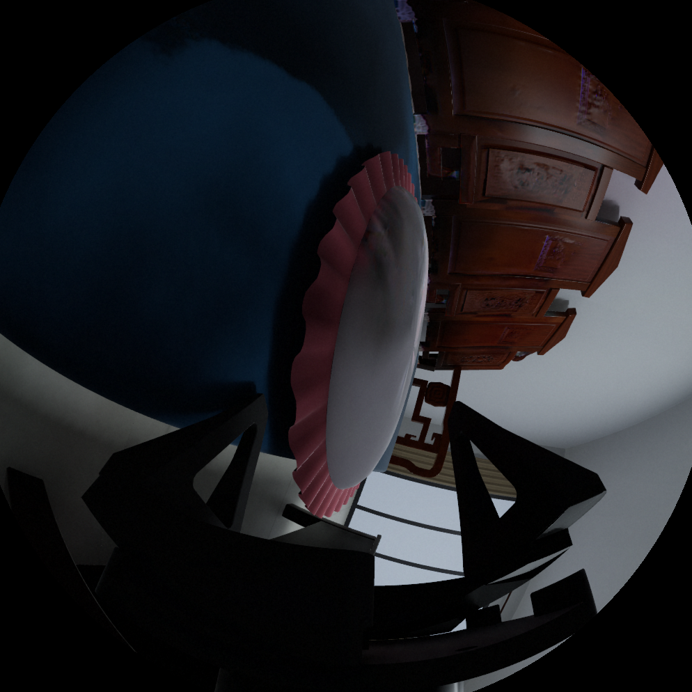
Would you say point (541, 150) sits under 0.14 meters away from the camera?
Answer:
no
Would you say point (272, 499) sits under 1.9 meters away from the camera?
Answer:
yes
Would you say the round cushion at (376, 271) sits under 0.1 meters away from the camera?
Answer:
no
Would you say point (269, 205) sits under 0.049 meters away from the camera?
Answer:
no
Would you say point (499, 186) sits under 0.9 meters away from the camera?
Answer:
yes
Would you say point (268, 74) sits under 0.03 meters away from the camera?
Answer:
no
